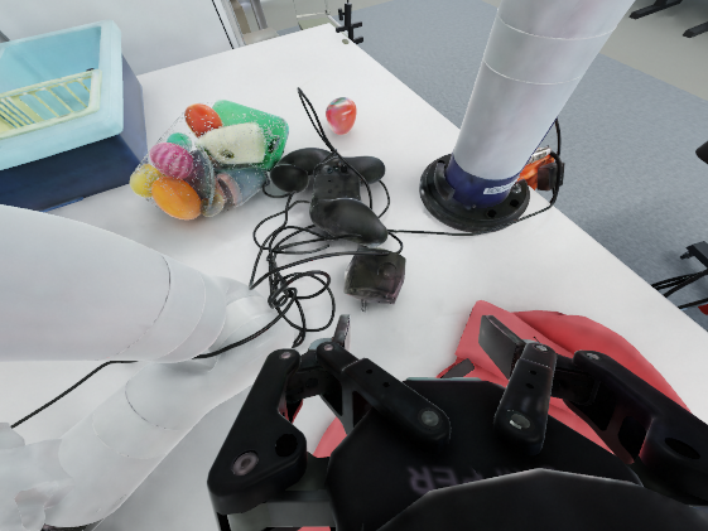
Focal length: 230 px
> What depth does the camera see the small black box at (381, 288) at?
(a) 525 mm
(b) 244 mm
b
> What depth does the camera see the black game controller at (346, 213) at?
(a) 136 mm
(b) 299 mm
b
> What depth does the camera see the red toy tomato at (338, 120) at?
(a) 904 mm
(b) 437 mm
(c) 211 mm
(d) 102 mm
b
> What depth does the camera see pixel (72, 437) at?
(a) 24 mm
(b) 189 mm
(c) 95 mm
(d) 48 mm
b
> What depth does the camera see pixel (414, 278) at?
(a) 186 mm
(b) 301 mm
b
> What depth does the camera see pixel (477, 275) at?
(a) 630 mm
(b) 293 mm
b
